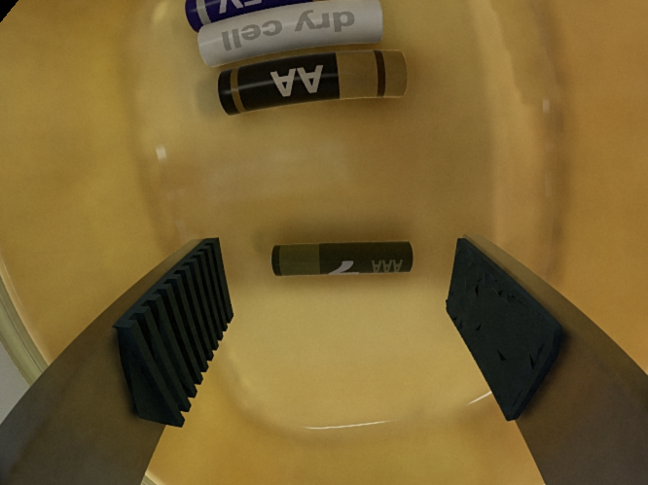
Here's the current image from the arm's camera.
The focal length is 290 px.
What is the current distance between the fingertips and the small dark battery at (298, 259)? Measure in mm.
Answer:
~17 mm
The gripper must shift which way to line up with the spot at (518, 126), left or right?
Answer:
Right
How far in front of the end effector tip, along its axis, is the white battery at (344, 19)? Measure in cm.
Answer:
~0.8 cm
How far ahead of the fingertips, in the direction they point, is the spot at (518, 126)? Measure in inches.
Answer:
~0.8 in
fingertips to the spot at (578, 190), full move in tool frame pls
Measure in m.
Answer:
Right 0.083 m, up 0.029 m and forward 0.009 m
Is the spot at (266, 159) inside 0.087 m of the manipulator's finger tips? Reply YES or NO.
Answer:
YES
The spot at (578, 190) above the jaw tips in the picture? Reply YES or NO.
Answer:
YES
